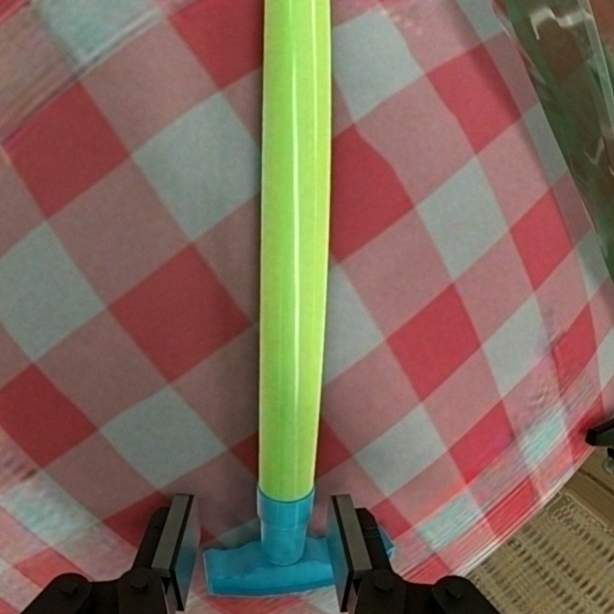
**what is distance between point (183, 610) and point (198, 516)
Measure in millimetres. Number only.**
37

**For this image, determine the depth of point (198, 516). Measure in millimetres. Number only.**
128

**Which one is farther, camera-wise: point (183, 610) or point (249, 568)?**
point (249, 568)

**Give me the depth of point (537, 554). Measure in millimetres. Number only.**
353

